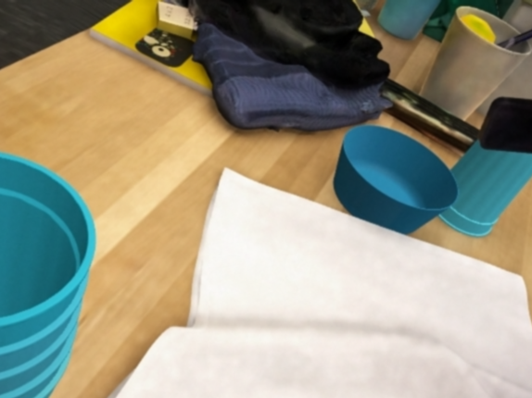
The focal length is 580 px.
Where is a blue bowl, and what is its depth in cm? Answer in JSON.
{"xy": [400, 191], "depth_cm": 59.4}
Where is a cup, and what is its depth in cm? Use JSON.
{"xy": [475, 58], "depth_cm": 66.8}
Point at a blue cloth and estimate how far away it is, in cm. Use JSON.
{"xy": [259, 87], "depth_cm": 57.5}
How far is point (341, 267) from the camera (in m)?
0.492
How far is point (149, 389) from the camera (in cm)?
34.5
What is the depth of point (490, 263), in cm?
56.9
